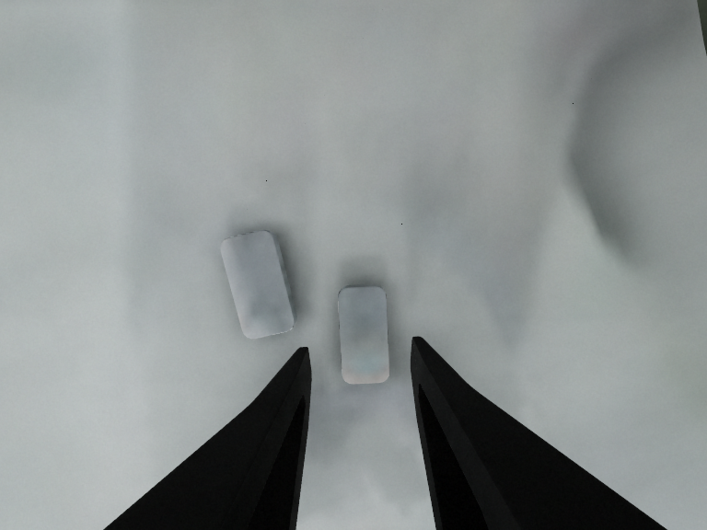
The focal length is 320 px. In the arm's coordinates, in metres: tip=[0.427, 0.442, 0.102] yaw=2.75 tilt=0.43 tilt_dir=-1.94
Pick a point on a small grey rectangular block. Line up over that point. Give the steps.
Small grey rectangular block: pixel (354, 319)
Going straight down, the gripper lands at: (360, 348)
Gap right in the picture ≈ -0.001 m
Gap up in the picture ≈ 0.010 m
Picture right, in the arm's axes = (cos(yaw), sin(yaw)) = (cos(2.75), sin(2.75)) = (-0.924, 0.382)
Picture up, in the arm's axes = (-sin(yaw), cos(yaw)) = (-0.382, -0.924)
Move = gap right * picture right + gap up * picture up = -0.001 * (-0.924, 0.382) + 0.010 * (-0.382, -0.924) = (-0.003, -0.010) m
Goal = tip + move = (0.427, 0.442) + (-0.003, -0.010) = (0.424, 0.432) m
Length of the move = sqrt((-0.003)^2 + (-0.010)^2) = 0.010 m
Already lined up (within 0.02 m)? 0.010 < 0.02, so yes
